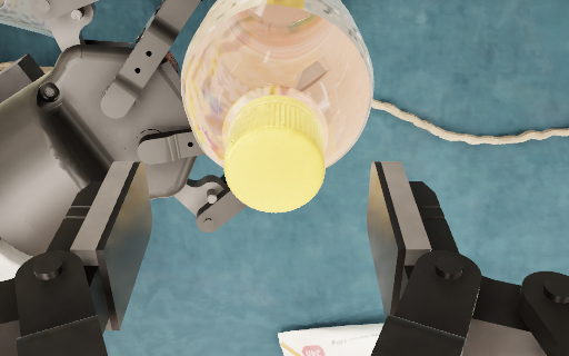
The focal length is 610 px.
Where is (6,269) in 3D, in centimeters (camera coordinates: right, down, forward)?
(-12.3, 4.0, 26.8)

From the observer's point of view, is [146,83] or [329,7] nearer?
[329,7]

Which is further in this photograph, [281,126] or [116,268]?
[281,126]

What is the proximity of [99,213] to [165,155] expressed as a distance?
5.94 inches

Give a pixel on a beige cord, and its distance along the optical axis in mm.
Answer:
(481, 139), 408 mm

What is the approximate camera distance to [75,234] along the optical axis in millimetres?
130

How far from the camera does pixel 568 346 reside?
97 millimetres

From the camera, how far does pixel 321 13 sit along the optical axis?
194 millimetres

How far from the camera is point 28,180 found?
10.10 inches

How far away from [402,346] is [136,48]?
0.204 metres

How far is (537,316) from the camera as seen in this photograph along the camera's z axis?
103 mm

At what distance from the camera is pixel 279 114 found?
0.168m

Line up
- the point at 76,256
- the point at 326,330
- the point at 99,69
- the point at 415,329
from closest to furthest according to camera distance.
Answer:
the point at 415,329 → the point at 76,256 → the point at 99,69 → the point at 326,330

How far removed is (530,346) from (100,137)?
0.220 metres

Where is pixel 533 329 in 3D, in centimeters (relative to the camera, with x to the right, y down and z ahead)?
(4.3, 2.6, 10.4)

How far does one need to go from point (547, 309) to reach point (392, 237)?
0.032 m

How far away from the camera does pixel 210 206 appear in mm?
301

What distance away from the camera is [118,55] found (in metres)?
0.267
